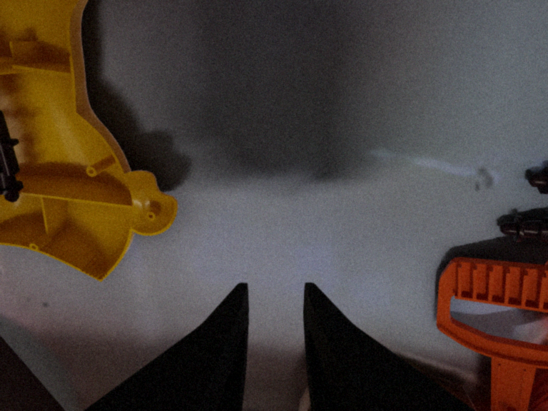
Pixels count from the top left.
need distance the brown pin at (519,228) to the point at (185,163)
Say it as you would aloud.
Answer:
one hundred fifty-one millimetres
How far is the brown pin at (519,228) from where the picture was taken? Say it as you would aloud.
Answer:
one hundred forty-eight millimetres
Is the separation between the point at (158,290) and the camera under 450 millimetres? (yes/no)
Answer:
yes
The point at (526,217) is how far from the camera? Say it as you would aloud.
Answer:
one hundred fifty-five millimetres
